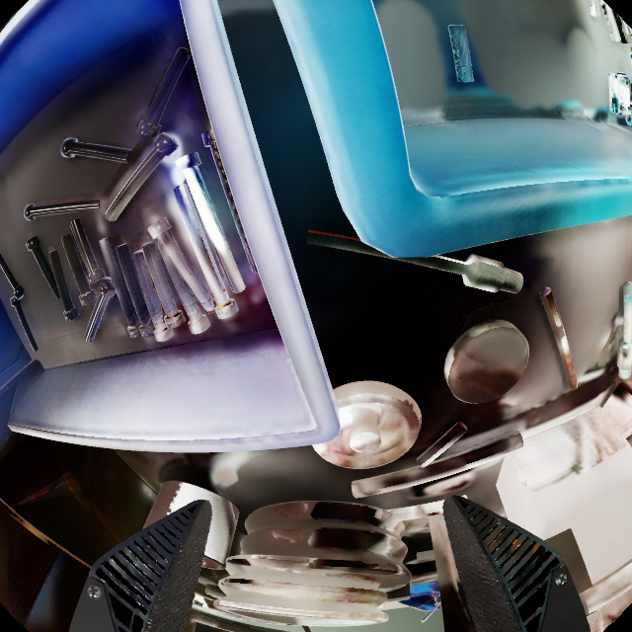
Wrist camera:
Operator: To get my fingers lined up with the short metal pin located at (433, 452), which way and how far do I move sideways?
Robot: Right: 0.082 meters
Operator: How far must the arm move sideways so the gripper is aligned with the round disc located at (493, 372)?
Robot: Right: 0.099 meters
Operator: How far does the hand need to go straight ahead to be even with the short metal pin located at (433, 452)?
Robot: About 0.060 meters
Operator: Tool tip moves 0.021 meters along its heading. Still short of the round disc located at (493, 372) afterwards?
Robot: Yes
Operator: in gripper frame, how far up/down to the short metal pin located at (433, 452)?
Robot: Down: 0.061 meters
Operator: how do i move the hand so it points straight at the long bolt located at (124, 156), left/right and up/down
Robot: Left: 0.098 meters, then up: 0.136 meters
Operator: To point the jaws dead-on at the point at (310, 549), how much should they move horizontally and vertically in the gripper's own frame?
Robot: Left: 0.010 meters, then down: 0.142 meters
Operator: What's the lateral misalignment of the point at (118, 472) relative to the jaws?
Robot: Left: 0.215 meters
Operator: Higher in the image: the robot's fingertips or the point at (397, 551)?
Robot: The robot's fingertips
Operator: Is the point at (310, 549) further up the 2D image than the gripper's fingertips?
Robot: No
